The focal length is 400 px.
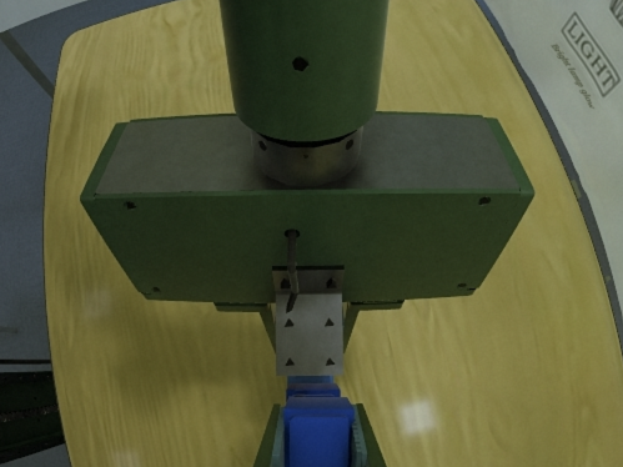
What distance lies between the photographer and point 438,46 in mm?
461

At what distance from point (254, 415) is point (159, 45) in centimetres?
45.5

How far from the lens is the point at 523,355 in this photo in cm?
36.1

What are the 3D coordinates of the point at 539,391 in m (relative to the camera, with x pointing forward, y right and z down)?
(0.350, 0.237, 0.168)

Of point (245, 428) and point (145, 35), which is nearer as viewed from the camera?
point (245, 428)

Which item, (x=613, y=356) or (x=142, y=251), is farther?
(x=613, y=356)

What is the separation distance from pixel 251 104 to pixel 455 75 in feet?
1.418

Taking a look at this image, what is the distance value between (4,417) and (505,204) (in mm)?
680

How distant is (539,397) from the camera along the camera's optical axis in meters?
0.349

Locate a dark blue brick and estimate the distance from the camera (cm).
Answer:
(315, 435), 16.3 cm

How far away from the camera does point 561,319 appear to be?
370 millimetres

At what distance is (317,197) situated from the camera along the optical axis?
0.395 feet

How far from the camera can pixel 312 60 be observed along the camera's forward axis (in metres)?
0.083

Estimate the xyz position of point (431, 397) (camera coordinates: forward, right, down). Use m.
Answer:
(0.352, 0.114, 0.159)

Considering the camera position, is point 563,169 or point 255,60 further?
point 563,169

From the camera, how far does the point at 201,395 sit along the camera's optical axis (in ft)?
1.156

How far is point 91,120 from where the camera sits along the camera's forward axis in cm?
43.1
